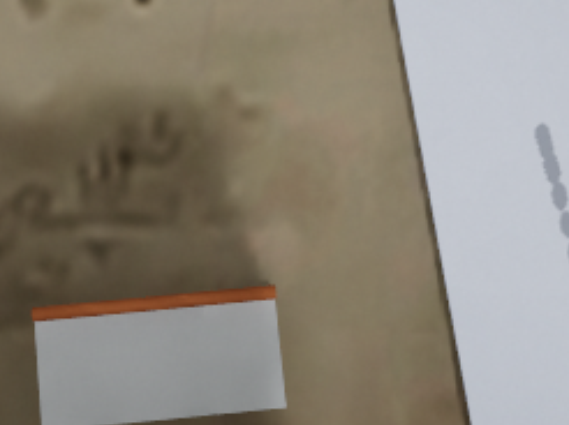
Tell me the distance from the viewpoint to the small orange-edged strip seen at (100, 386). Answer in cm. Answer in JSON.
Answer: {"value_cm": 15.7}
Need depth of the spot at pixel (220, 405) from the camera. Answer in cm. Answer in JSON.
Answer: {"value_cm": 15.8}
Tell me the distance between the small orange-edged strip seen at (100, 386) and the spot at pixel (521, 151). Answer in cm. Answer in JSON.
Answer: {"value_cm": 8.1}
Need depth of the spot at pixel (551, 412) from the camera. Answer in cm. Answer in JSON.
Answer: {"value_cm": 16.2}
